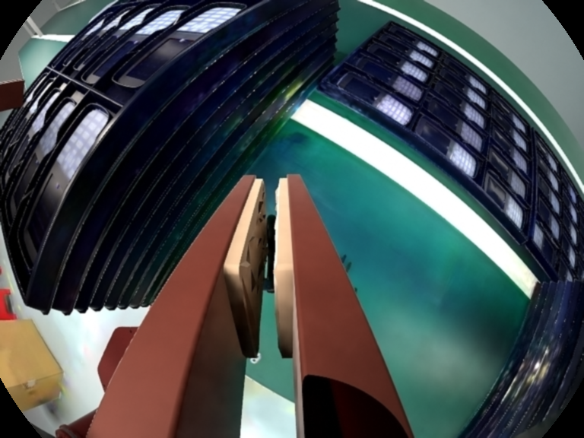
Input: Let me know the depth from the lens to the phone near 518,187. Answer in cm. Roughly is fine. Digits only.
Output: 27
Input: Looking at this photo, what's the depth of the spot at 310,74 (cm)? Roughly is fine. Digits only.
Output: 26
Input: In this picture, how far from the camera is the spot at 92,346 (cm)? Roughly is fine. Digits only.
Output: 85
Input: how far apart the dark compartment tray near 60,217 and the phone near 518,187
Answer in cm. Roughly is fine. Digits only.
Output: 58
